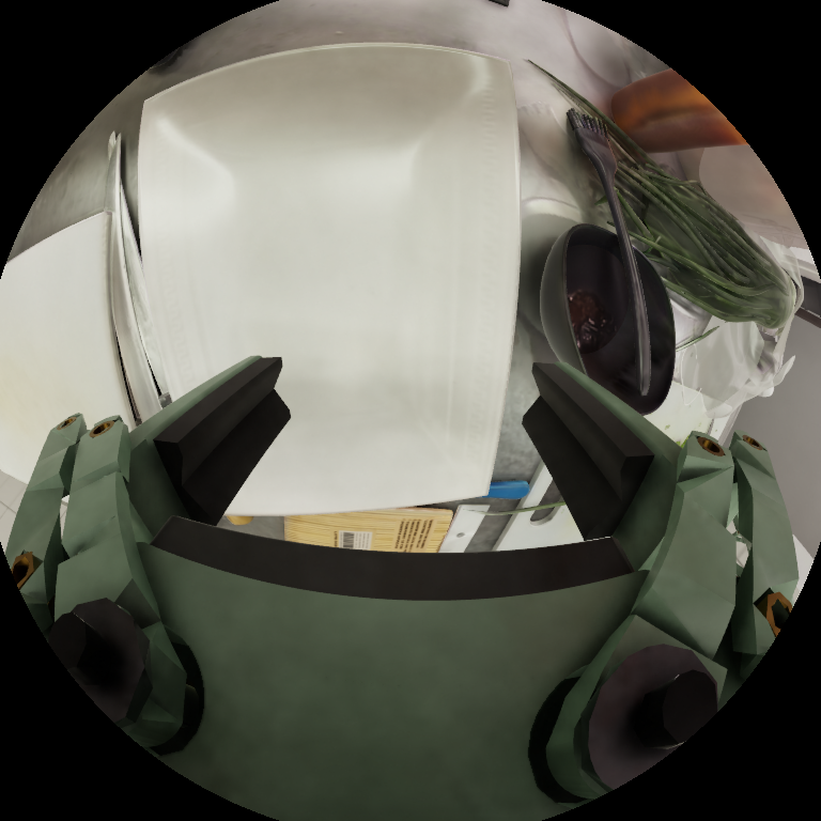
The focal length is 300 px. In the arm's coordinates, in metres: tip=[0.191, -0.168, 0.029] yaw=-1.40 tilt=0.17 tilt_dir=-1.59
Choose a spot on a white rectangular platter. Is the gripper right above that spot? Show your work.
White rectangular platter: at (381, 264)
Going straight down, the gripper lands at: (390, 326)
Gap right in the image ≈ -0.005 m
Gap up in the image ≈ 0.036 m
Image right, in the arm's axes = (cos(yaw), sin(yaw)) = (cos(-1.40), sin(-1.40)) = (0.170, -0.985)
Image up, in the arm's axes = (-sin(yaw), cos(yaw)) = (0.985, 0.170)
Move = gap right × image right + gap up × image up = -0.005 × (0.170, -0.985) + 0.036 × (0.985, 0.170) = (0.035, 0.011) m
Goal = tip + move = (0.191, -0.168) + (0.035, 0.011) = (0.226, -0.157) m
Distance to move = √(0.035² + 0.011²) = 0.037 m
Lined up (within 0.02 m)? 0.037 ≥ 0.02, so no
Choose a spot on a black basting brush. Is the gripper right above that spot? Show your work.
Black basting brush: at (601, 160)
Going straight down, the gripper lands at: (390, 326)
Gap right in the image ≈ 0.132 m
Gap up in the image ≈ 0.125 m
Image right, in the arm's axes = (cos(yaw), sin(yaw)) = (cos(-1.40), sin(-1.40)) = (0.170, -0.985)
Image up, in the arm's axes = (-sin(yaw), cos(yaw)) = (0.985, 0.170)
Move = gap right × image right + gap up × image up = 0.132 × (0.170, -0.985) + 0.125 × (0.985, 0.170) = (0.146, -0.109) m
Goal = tip + move = (0.191, -0.168) + (0.146, -0.109) = (0.337, -0.277) m
Distance to move = √(0.146² + (-0.109)²) = 0.182 m
Lined up (within 0.02 m)? 0.182 ≥ 0.02, so no
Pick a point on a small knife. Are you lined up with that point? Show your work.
Small knife: at (519, 489)
Going straight down, the gripper lands at: (390, 326)
Gap right in the image ≈ 0.111 m
Gap up in the image ≈ -0.142 m
Image right, in the arm's axes = (cos(yaw), sin(yaw)) = (cos(-1.40), sin(-1.40)) = (0.170, -0.985)
Image up, in the arm's axes = (-sin(yaw), cos(yaw)) = (0.985, 0.170)
Move = gap right × image right + gap up × image up = 0.111 × (0.170, -0.985) + (-0.142) × (0.985, 0.170) = (-0.121, -0.133) m
Goal = tip + move = (0.191, -0.168) + (-0.121, -0.133) = (0.070, -0.301) m
Distance to move = √((-0.121)² + (-0.133)²) = 0.180 m
Lined up (within 0.02 m)? 0.180 ≥ 0.02, so no
